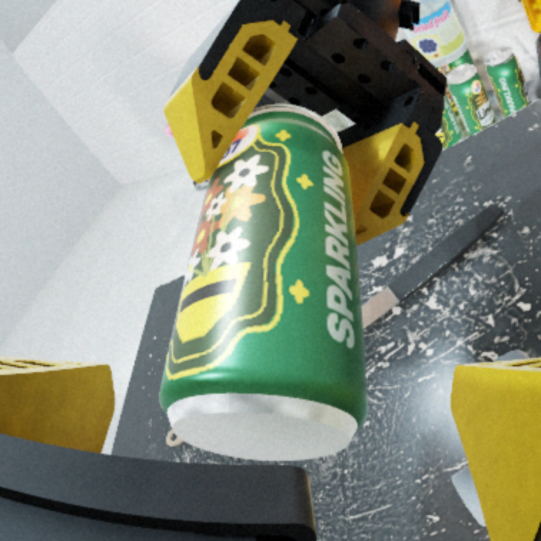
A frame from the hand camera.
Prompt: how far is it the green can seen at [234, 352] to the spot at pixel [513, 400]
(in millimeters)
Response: 62

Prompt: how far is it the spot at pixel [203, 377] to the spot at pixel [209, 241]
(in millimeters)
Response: 45

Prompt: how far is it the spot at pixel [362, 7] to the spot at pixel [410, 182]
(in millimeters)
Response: 81

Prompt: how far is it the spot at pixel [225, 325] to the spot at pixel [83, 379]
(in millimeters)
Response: 38

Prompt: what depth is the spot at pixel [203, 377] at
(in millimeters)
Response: 103

